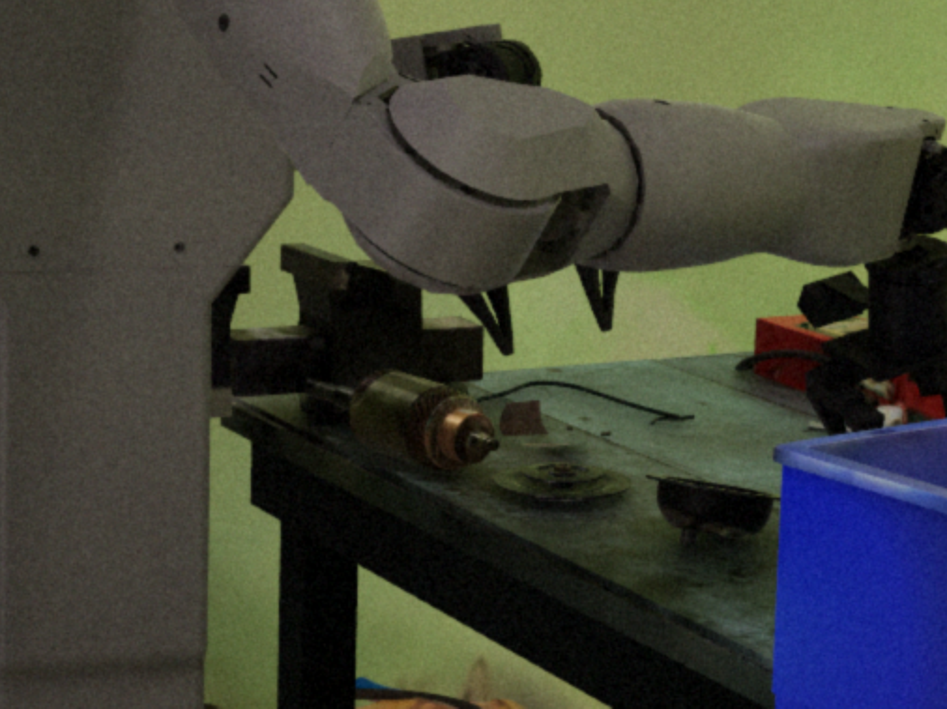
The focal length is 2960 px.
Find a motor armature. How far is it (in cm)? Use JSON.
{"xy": [420, 405], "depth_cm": 242.3}
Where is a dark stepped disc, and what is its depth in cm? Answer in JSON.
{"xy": [568, 477], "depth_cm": 234.3}
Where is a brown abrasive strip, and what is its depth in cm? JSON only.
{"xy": [530, 410], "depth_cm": 262.1}
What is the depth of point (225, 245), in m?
2.14
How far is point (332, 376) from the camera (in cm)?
258.8
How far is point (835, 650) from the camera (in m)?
1.79
